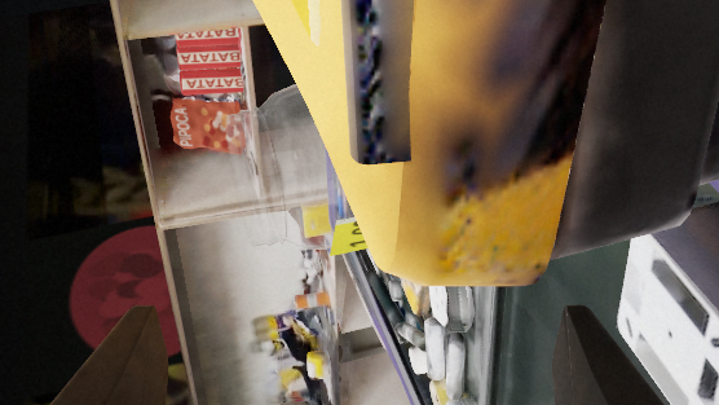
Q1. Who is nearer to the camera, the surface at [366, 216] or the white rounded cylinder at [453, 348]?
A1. the surface at [366, 216]

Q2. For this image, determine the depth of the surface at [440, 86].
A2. 108 millimetres

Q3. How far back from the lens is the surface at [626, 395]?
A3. 106 millimetres

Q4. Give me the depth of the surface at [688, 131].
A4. 127 millimetres

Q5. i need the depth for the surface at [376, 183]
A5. 123 millimetres

